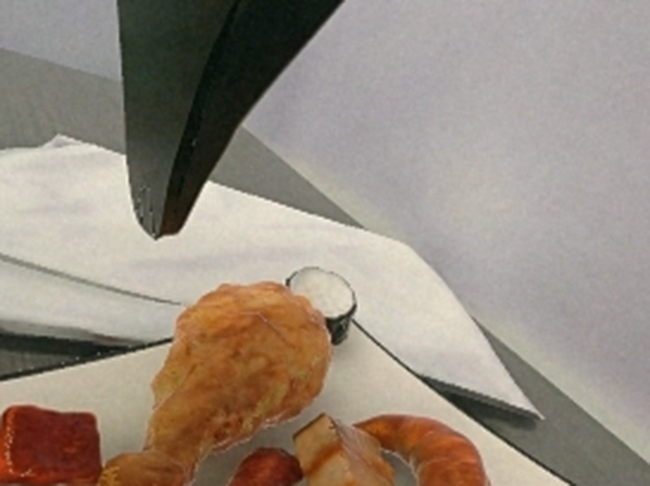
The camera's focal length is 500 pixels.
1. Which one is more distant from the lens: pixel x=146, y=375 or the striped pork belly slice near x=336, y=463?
Pixel x=146, y=375
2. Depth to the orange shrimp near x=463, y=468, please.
Around 0.140 metres
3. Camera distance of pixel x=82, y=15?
Around 0.731 metres
